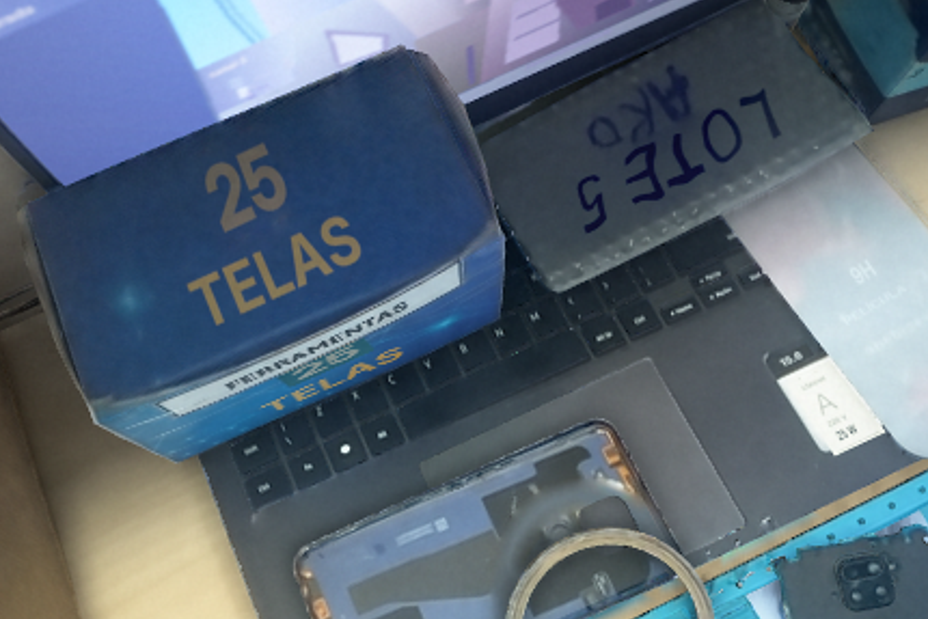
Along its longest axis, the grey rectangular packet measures 17.6 cm.
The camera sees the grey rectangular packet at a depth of 40.1 cm.
